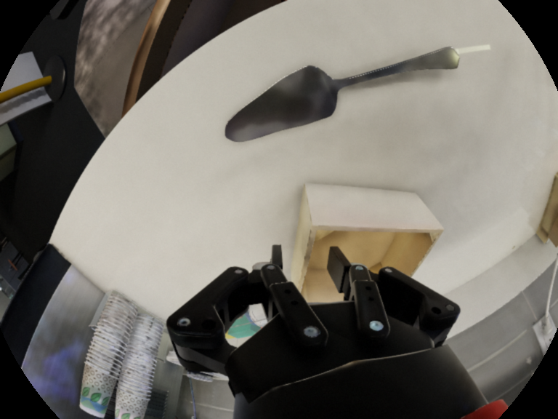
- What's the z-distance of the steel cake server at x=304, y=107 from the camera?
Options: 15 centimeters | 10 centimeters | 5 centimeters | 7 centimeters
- 15 centimeters
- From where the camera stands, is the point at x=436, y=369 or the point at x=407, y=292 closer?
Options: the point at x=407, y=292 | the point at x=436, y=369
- the point at x=436, y=369
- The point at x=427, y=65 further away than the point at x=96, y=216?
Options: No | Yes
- No
